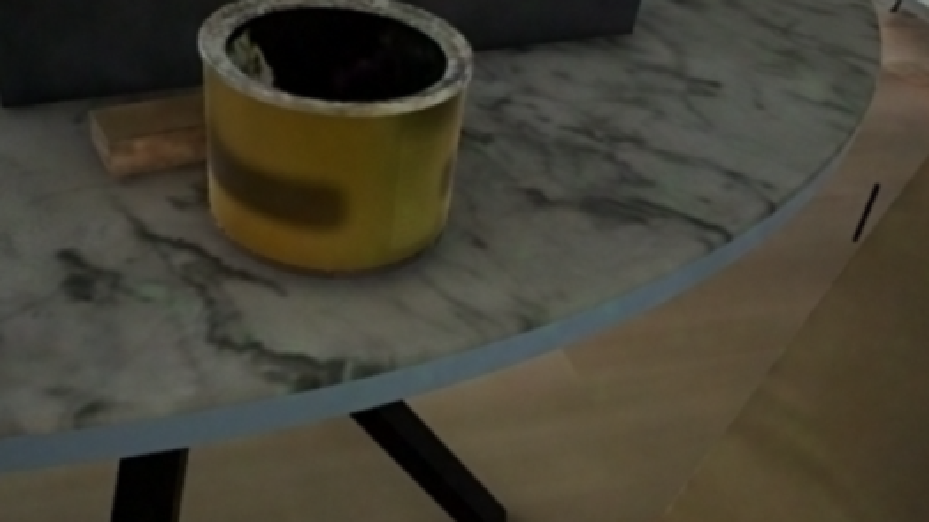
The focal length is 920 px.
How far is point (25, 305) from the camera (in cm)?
26.8
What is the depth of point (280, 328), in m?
0.271
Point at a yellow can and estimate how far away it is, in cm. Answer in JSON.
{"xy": [358, 177], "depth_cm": 26.9}
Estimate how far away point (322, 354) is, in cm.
26.4
